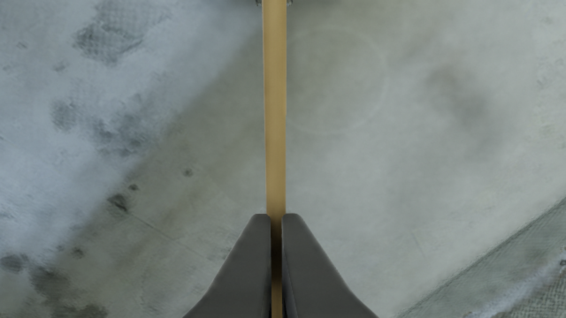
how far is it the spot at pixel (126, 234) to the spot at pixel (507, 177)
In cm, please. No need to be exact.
13 centimeters
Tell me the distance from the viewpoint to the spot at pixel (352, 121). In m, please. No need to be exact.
0.19 meters
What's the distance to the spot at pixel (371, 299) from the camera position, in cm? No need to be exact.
23 centimeters
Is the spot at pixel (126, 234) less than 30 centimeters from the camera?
yep
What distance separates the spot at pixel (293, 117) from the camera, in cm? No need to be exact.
19 centimeters
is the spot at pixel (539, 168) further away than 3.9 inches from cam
yep
